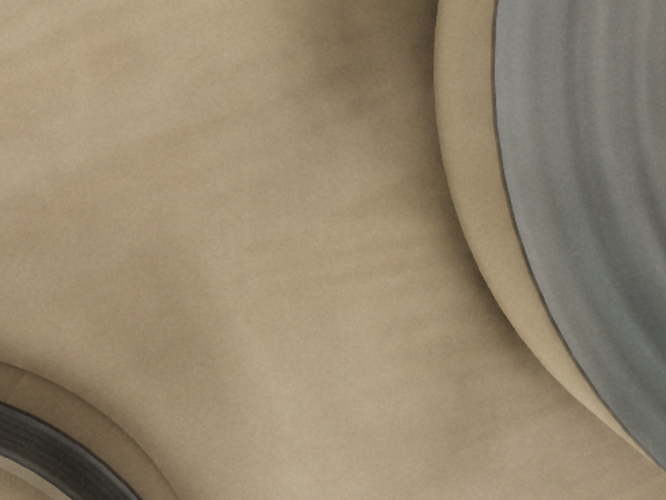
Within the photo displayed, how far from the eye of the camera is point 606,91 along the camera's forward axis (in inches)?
7.08

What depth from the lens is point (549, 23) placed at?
179mm

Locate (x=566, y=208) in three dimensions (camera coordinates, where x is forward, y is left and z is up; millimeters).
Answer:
(181, -28, 5)

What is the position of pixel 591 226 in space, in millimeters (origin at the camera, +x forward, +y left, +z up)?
(181, -31, 3)

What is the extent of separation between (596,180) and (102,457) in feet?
0.249

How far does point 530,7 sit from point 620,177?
0.075ft

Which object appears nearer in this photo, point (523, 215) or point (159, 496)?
point (523, 215)

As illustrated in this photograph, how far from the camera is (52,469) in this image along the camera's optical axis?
0.201 metres

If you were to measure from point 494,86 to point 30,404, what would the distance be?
78 millimetres

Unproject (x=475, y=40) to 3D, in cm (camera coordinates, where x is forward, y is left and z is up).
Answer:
(18.9, -1.8, 2.6)

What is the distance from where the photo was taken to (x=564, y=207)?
0.594 ft

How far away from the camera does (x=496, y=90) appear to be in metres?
0.179

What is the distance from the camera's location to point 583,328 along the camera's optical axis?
0.599 ft

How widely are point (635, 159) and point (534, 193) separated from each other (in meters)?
0.012

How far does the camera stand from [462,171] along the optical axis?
0.209 m

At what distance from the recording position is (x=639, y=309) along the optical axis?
0.183 meters

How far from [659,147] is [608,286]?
0.057 feet

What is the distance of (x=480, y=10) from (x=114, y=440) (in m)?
0.081

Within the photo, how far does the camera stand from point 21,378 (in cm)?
21.7
